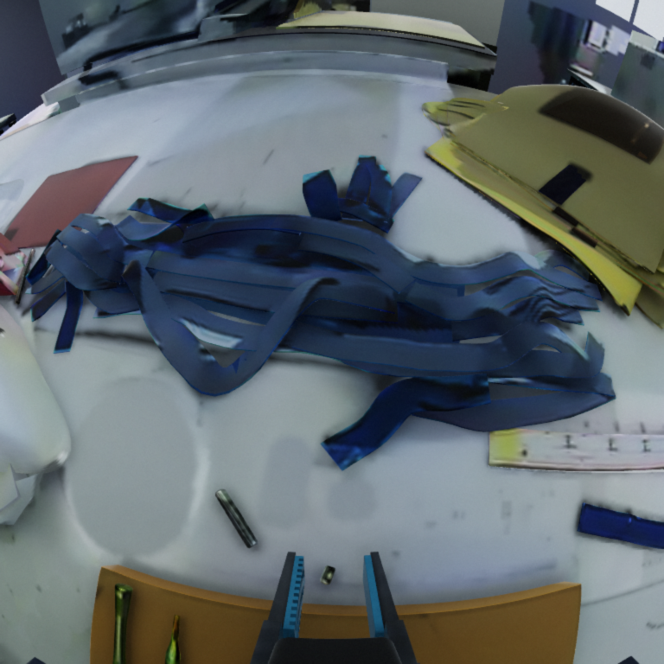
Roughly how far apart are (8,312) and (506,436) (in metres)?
0.475

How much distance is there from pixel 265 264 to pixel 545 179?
334mm

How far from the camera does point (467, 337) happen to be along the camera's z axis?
0.678 feet

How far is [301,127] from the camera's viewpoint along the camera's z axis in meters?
0.407

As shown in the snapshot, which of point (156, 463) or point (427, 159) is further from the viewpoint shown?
point (427, 159)

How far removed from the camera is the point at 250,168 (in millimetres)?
348

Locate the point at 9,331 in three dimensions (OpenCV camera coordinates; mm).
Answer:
(-293, 0, 205)

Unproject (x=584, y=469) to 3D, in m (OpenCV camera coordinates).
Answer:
(0.172, 0.093, 0.171)

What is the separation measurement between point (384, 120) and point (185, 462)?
1.600 ft

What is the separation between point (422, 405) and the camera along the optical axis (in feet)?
0.611

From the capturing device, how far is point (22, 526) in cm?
14.3

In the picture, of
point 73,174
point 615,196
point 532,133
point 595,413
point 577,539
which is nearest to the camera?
point 577,539

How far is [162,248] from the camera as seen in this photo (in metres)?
0.263

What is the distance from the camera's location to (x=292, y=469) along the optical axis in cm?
18.2

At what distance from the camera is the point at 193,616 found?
11.8 cm

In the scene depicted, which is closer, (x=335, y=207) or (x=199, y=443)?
(x=199, y=443)

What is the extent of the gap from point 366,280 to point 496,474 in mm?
157
